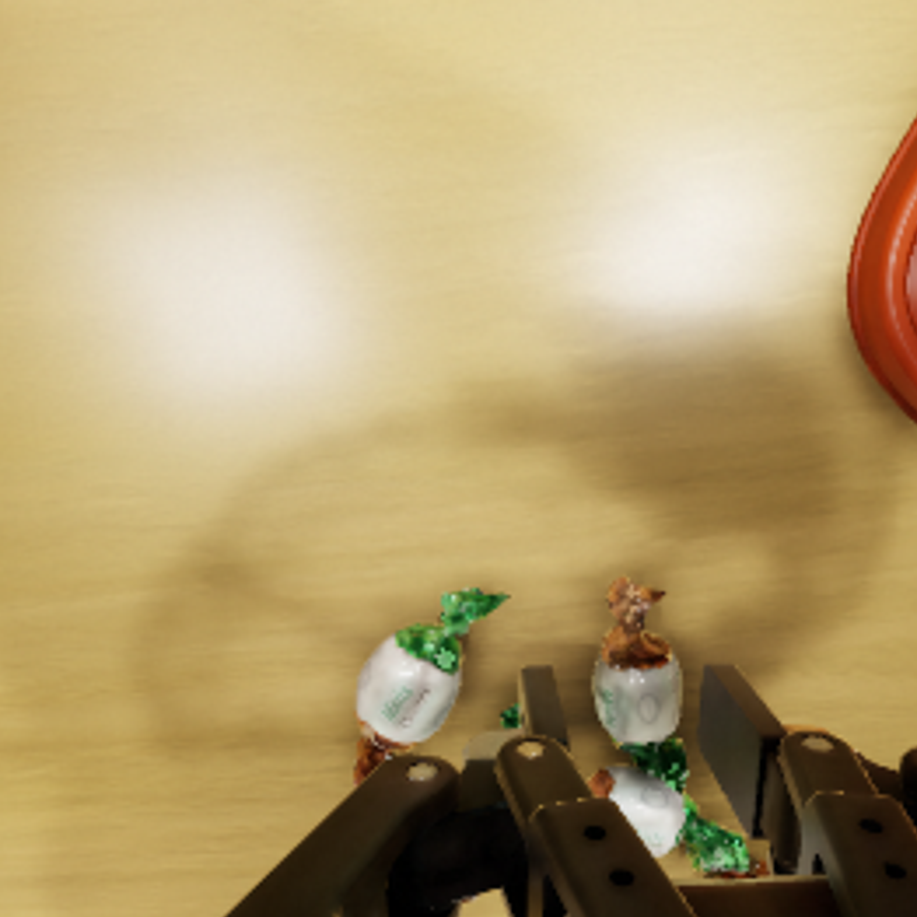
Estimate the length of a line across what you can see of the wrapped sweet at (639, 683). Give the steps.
True span: about 2.2 cm
Opposite edges: (592, 686), (682, 682)
Span in the image = sqrt((682 - 592)^2 + (686 - 682)^2) = 90 px
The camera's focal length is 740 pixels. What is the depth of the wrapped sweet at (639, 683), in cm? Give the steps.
Depth = focal length * true span / span in the image = 740 * 2.2 / 90 = 18.1 cm
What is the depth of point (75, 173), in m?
0.16
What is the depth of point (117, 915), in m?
0.20
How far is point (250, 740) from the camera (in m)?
0.19
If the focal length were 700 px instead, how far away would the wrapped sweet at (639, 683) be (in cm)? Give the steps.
Depth = focal length * true span / span in the image = 700 * 2.2 / 90 = 17.1 cm
